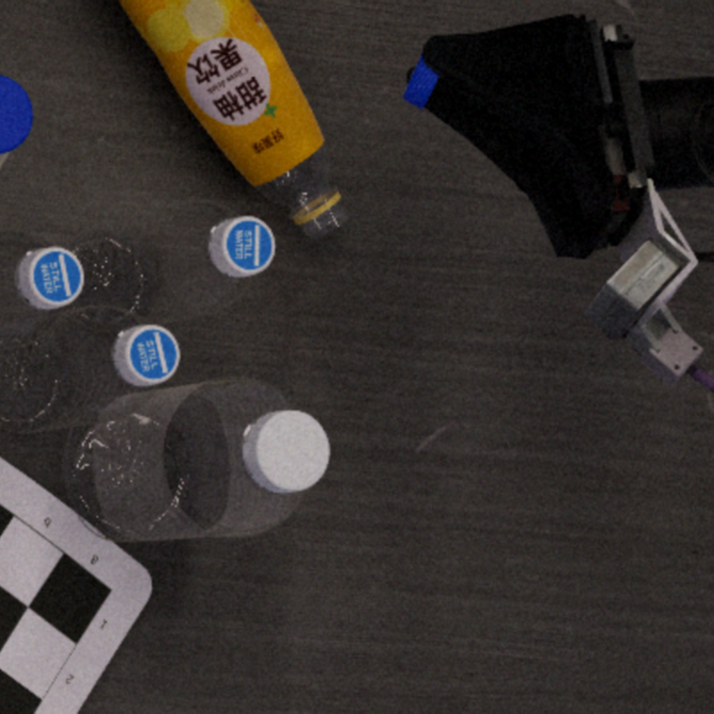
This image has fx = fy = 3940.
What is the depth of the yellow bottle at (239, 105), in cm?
221.9
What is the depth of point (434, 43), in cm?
200.0
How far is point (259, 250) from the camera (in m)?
2.008
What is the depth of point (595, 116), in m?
1.976
